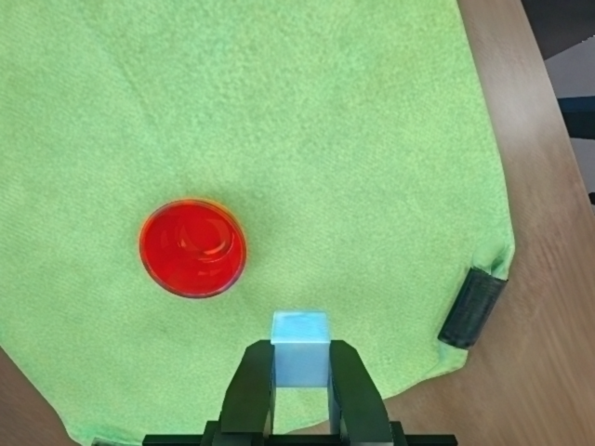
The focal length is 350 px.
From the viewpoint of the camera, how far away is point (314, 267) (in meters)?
0.188

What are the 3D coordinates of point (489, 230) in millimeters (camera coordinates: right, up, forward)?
(101, -4, 183)

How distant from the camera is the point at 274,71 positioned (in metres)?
0.159

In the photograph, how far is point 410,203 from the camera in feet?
0.585

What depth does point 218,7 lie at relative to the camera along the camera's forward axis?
0.495ft

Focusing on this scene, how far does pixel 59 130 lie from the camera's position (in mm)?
165

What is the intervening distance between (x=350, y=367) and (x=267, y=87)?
12.5 cm

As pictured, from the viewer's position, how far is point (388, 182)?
0.574 feet

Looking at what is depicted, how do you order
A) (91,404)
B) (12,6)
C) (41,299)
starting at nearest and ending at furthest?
1. (12,6)
2. (41,299)
3. (91,404)

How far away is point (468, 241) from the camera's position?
0.185m

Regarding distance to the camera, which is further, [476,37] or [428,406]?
[428,406]

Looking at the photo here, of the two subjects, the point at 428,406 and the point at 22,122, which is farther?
the point at 428,406

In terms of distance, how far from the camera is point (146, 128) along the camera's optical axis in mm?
165

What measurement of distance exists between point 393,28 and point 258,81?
0.064 metres

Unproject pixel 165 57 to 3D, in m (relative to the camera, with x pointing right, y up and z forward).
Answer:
(-0.059, 0.075, 0.156)

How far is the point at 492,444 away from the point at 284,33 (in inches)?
10.95

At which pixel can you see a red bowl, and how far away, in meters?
(200, 231), 0.178 meters

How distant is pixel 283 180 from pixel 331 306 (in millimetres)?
76
